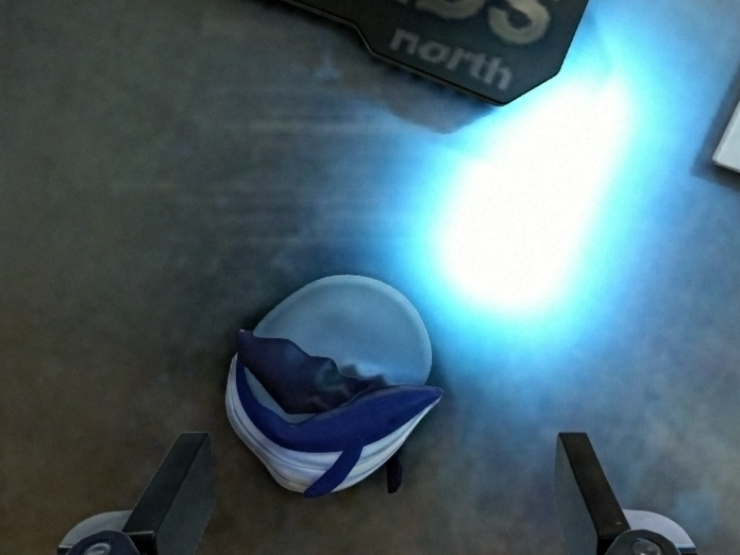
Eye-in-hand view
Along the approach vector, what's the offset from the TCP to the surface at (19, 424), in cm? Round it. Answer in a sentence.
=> Depth-wise, along the approach, the surface at (19, 424) lies in front of the fingers by 3cm.
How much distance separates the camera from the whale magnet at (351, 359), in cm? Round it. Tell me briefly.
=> The depth of the whale magnet at (351, 359) is 20cm.
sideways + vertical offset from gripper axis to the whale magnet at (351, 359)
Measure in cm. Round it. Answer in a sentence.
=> Before approaching the whale magnet at (351, 359), the arm must first move 1cm to the left and 1cm up.
